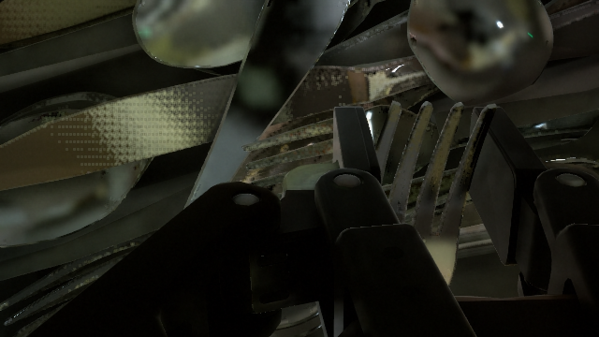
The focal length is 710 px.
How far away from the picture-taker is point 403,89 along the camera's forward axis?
23.0 cm

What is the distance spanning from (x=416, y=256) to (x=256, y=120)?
0.422 feet

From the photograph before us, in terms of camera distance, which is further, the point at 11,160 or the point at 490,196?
the point at 11,160

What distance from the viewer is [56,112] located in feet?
0.760

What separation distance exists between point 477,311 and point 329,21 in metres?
0.135

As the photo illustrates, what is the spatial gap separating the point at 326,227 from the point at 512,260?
0.155 feet

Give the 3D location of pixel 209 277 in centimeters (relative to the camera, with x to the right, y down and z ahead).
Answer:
(-1.4, 1.7, 10.7)

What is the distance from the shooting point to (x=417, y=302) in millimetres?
88

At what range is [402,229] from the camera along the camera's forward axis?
0.340 feet

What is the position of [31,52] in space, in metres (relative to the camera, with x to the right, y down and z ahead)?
(-0.082, -0.035, 0.216)

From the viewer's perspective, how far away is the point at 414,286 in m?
0.091

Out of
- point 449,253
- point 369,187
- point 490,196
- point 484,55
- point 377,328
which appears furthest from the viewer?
point 484,55

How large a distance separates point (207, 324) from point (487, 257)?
16.3 centimetres

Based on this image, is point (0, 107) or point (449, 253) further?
point (0, 107)

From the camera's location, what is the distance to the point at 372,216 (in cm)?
11.5

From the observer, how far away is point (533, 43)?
0.701 ft

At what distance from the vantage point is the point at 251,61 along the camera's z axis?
0.704 ft
